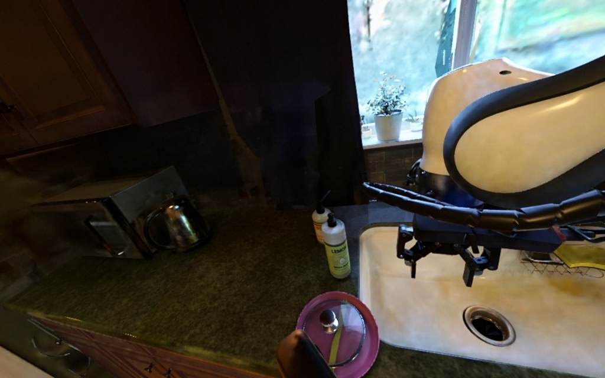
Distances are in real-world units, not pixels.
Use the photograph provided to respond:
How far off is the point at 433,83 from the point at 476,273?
0.315m

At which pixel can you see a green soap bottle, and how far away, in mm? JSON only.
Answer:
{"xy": [335, 250], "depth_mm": 534}

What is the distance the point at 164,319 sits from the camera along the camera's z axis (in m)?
0.592

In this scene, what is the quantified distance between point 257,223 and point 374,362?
2.177 feet

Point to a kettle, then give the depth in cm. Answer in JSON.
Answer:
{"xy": [175, 209], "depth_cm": 78.3}

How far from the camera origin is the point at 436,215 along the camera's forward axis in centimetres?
14.5

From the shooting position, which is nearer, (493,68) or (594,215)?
(594,215)

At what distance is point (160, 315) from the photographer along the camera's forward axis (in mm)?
607

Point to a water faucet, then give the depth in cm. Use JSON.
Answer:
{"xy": [411, 181], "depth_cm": 57.7}

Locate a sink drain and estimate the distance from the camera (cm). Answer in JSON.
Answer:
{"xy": [487, 323], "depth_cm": 65.0}

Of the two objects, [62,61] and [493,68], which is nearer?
[493,68]

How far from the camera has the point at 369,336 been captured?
1.460ft

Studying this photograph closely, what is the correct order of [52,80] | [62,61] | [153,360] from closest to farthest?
[62,61]
[52,80]
[153,360]

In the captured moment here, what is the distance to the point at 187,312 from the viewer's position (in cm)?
59.5

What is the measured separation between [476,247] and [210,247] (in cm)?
87.6

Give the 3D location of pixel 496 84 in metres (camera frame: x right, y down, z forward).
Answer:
(0.213, -0.115, 0.221)

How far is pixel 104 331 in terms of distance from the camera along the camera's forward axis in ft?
1.989

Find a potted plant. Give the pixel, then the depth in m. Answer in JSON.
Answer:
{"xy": [390, 130], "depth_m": 0.706}

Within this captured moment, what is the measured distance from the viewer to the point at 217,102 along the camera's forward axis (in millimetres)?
826

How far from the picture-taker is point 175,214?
0.792 m

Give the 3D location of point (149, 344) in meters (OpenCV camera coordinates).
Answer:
(-0.415, 0.423, 0.547)

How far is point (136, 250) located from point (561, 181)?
3.693 ft
